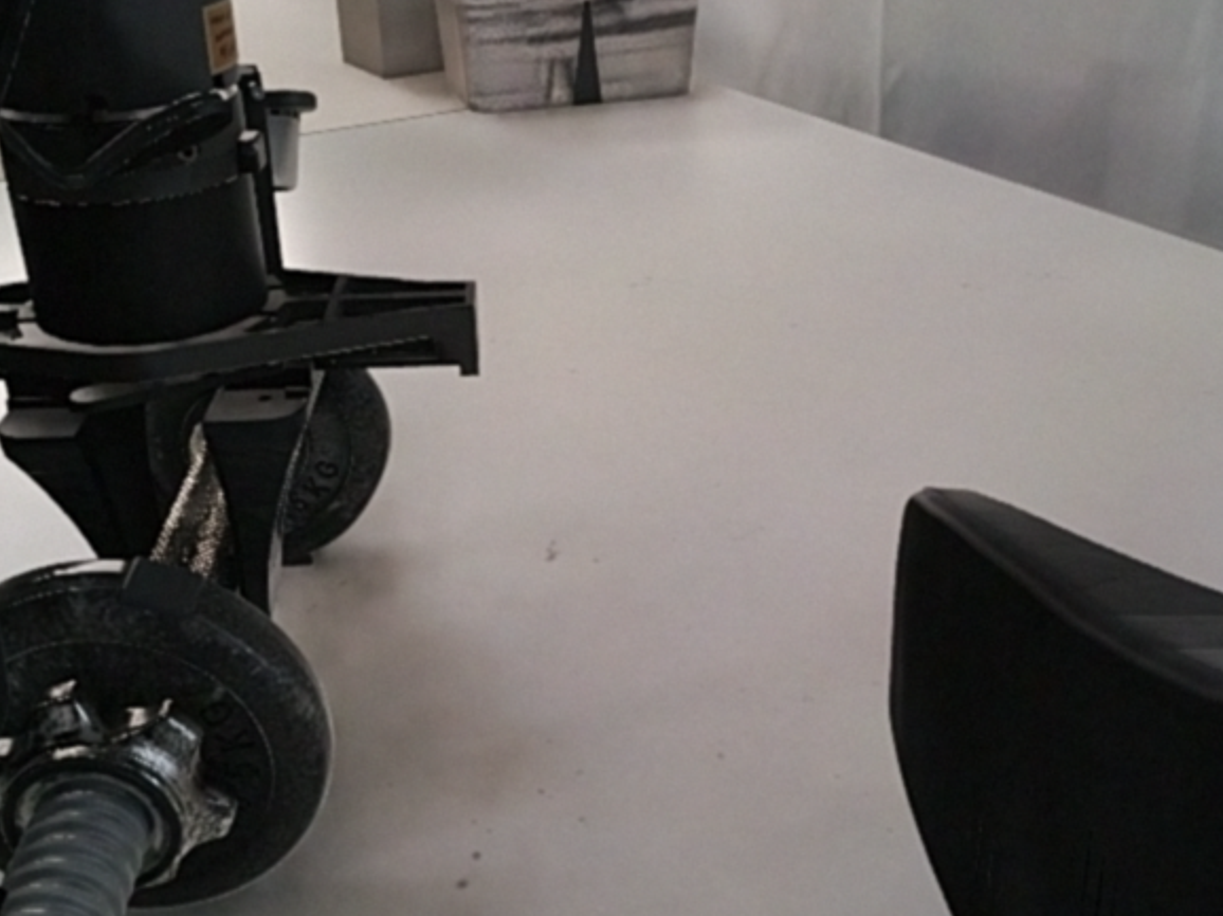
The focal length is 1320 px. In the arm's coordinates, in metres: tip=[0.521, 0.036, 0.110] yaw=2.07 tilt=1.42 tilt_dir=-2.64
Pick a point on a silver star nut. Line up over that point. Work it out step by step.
Silver star nut: at (11, 775)
Where the gripper would land: below the image
Offset right in the image ≈ -0.112 m
Offset up in the image ≈ 0.122 m
Image right, in the arm's axes = (cos(yaw), sin(yaw)) = (cos(2.07), sin(2.07)) = (-0.479, 0.878)
Image up, in the arm's axes = (-sin(yaw), cos(yaw)) = (-0.878, -0.479)
Move = offset right × image right + offset up × image up = -0.112 × (-0.479, 0.878) + 0.122 × (-0.878, -0.479) = (-0.053, -0.157) m
New position = tip + move = (0.521, 0.036) + (-0.053, -0.157) = (0.468, -0.121) m
Distance to move = √((-0.053)² + (-0.157)²) = 0.166 m
Lined up before the move (within 0.02 m)? 0.166 ≥ 0.02, so no
